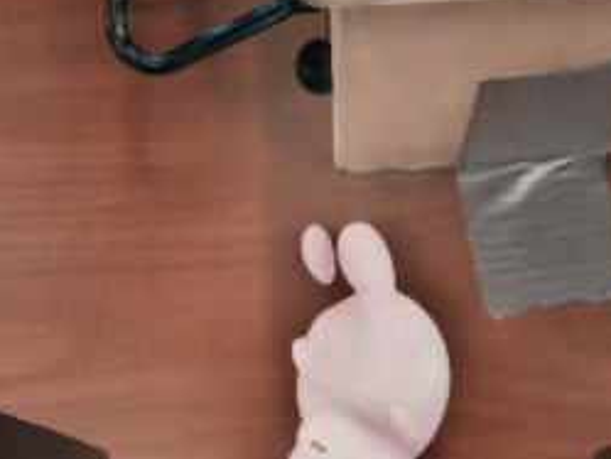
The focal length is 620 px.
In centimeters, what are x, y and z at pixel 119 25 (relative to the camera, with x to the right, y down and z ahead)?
(-5.4, -6.0, 17.8)

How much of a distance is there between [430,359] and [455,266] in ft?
0.134

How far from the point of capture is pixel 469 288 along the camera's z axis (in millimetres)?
192

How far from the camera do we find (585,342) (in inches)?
7.30

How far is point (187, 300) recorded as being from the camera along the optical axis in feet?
0.643

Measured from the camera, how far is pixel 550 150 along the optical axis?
194 millimetres

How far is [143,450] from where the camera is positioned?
184 millimetres

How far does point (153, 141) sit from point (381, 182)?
3.11 inches

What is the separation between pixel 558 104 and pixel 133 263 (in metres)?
0.136

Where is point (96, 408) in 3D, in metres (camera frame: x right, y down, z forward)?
(-0.060, 0.051, 0.188)

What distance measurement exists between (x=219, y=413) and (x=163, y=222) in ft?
0.204

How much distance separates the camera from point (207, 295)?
196 millimetres

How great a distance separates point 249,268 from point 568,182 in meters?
0.108

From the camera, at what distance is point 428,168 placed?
204 mm

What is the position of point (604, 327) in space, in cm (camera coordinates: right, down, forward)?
(9.1, 2.9, 18.6)

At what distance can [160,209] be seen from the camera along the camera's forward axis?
205mm

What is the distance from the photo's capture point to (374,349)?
0.163 m
